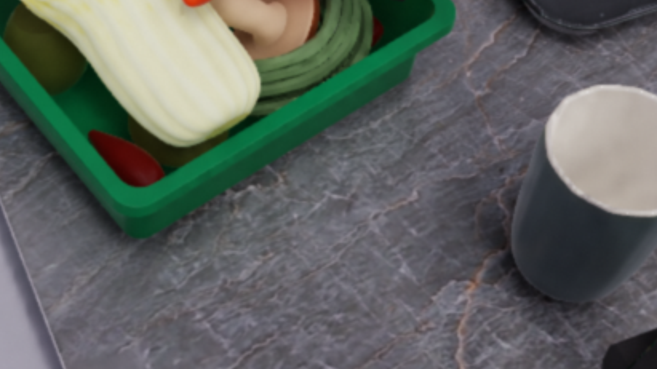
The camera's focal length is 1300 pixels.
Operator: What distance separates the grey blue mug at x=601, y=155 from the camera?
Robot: 29.1 inches.
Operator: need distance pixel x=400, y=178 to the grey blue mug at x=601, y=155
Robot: The distance is about 4.7 inches.
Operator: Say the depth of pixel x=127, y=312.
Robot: 28.0 inches from the camera.
